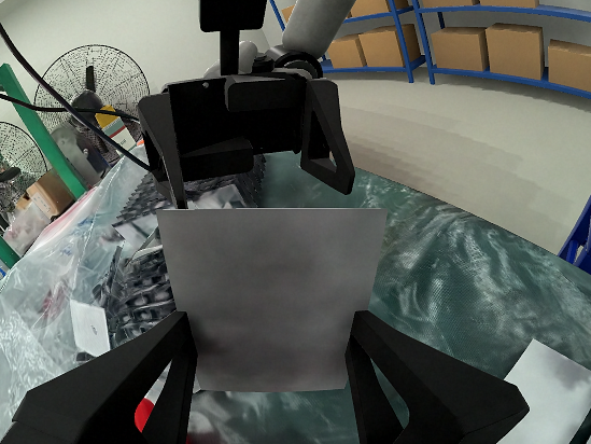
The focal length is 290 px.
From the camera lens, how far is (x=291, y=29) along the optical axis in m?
0.267

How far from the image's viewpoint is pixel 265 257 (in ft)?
0.279

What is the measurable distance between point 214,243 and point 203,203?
279mm

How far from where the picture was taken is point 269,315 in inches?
3.73

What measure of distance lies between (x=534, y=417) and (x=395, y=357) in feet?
0.477

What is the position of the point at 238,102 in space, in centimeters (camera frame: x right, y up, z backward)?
(-3.5, 7.5, -17.2)

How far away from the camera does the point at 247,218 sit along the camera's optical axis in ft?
0.260

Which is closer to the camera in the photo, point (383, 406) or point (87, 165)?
point (383, 406)

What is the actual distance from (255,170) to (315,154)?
22.5cm

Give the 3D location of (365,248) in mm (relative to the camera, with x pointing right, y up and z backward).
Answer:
(21, -8, -86)

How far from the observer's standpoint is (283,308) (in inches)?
3.70

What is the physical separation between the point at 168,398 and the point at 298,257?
0.218 ft

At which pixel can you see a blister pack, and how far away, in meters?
(270, 317), 0.095 meters

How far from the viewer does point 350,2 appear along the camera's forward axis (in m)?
0.248

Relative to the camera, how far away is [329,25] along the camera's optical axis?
0.852 ft

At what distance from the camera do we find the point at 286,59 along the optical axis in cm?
27.4

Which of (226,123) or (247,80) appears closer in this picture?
(247,80)

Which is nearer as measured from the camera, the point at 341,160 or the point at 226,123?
the point at 341,160
